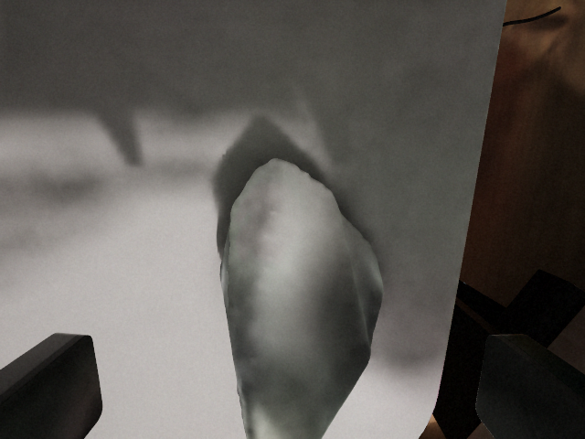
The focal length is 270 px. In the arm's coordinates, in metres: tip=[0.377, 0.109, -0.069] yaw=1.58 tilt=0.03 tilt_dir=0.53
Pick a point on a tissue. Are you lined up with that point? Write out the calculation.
Tissue: at (270, 279)
Spot straight below the gripper: (290, 316)
Gap right in the picture ≈ -0.007 m
Gap up in the picture ≈ 0.011 m
Picture right, in the arm's axes = (cos(yaw), sin(yaw)) = (cos(1.58), sin(1.58)) = (-0.009, 1.000)
Picture up, in the arm's axes = (-sin(yaw), cos(yaw)) = (-1.000, -0.009)
Move = gap right × picture right + gap up × picture up = -0.007 × (-0.009, 1.000) + 0.011 × (-1.000, -0.009) = (-0.011, -0.007) m
New position = tip + move = (0.377, 0.109) + (-0.011, -0.007) = (0.366, 0.102) m
Distance to move = √((-0.011)² + (-0.007)²) = 0.013 m
Lined up (within 0.02 m)? 0.013 < 0.02, so yes
